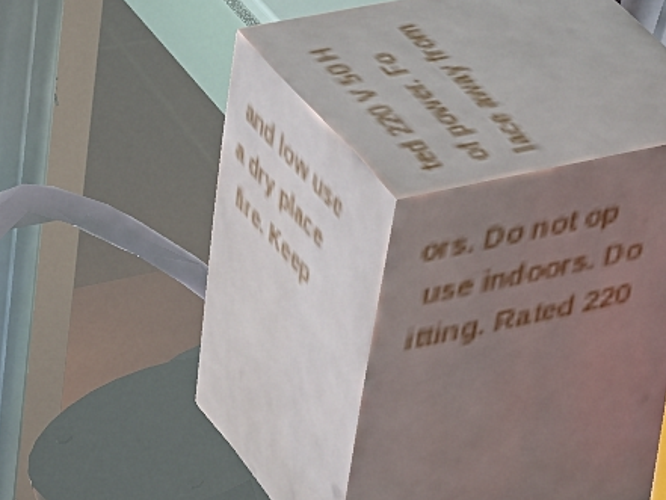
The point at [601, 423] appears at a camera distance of 65.1 centimetres.
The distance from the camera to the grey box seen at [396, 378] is 62.4 centimetres.
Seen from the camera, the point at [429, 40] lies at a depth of 64.0 centimetres.
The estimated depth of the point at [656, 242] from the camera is 63.5 centimetres.
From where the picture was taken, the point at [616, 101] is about 63.2 centimetres away.
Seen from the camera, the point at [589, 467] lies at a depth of 65.5 centimetres.
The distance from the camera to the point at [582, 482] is 65.6 centimetres.
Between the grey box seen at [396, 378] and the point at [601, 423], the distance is 4.2 centimetres.
